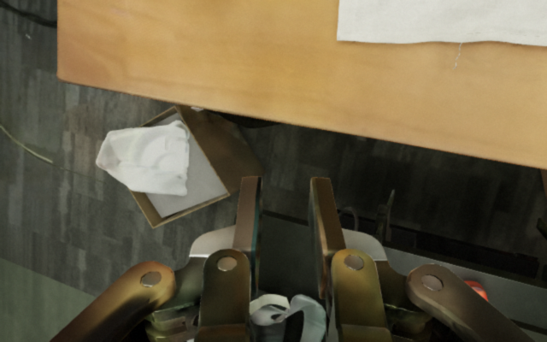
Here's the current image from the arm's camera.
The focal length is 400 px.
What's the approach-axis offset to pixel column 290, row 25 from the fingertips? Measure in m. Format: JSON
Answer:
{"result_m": 0.281}
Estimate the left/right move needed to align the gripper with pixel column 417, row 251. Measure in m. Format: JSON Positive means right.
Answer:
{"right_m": 0.168}
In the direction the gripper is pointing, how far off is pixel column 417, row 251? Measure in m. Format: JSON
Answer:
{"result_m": 0.220}
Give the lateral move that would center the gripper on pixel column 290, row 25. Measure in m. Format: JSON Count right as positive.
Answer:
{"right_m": 0.012}
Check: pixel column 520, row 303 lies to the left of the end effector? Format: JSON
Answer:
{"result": false}
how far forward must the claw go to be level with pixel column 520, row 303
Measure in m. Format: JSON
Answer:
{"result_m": 0.162}
